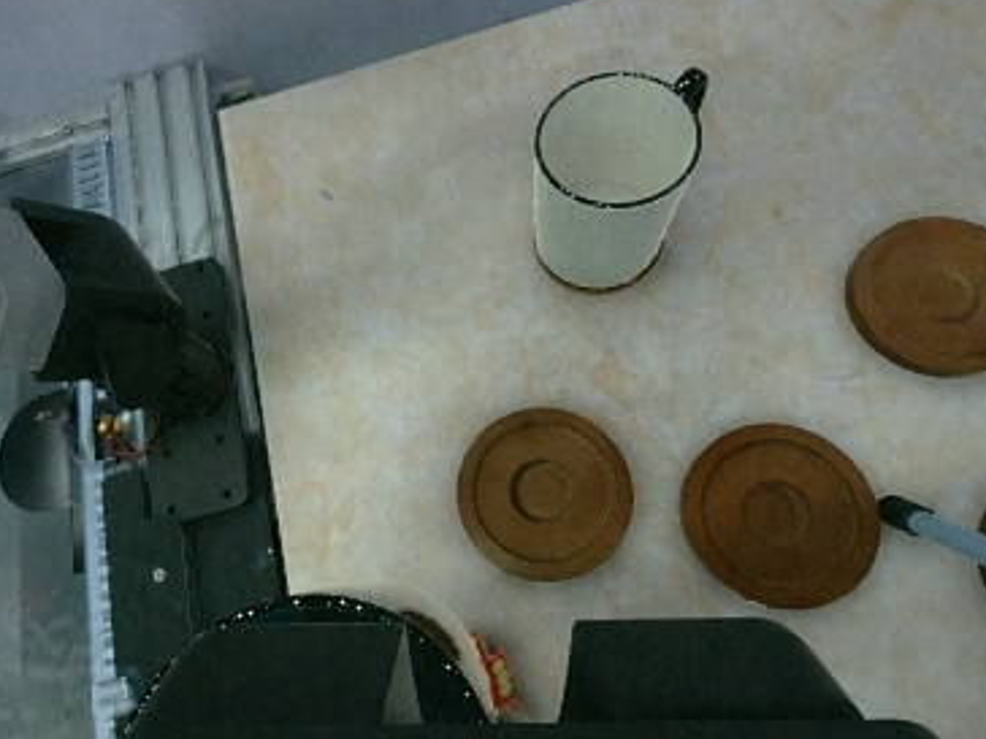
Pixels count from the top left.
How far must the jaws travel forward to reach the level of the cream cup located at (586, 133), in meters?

Around 0.281 m forward.

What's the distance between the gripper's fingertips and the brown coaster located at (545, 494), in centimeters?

Distance is 20.8 cm.

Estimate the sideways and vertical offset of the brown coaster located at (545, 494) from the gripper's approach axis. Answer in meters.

It's 0.044 m right and 0.041 m down in the gripper's frame.

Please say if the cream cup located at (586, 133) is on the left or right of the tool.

The answer is right.

